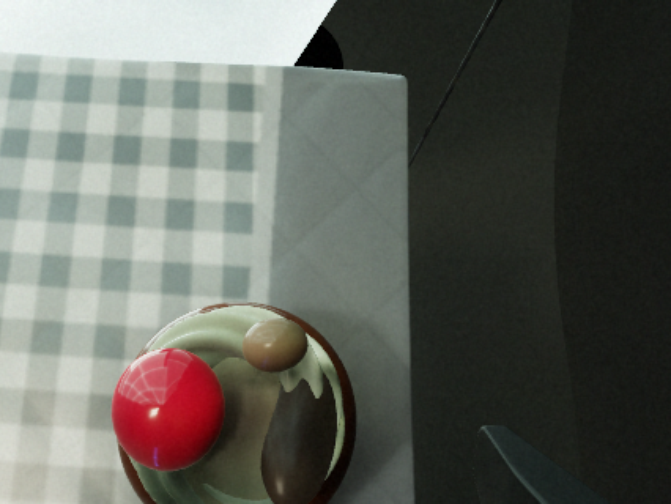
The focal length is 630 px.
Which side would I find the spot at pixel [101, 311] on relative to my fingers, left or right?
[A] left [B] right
[A] left
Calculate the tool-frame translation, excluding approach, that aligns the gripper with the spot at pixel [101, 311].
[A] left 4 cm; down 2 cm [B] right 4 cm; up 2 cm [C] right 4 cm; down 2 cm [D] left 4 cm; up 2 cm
[A] left 4 cm; down 2 cm
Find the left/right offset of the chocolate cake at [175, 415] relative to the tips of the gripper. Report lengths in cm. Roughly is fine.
left 1 cm
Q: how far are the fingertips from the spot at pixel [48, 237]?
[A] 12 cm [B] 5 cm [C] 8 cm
[A] 12 cm
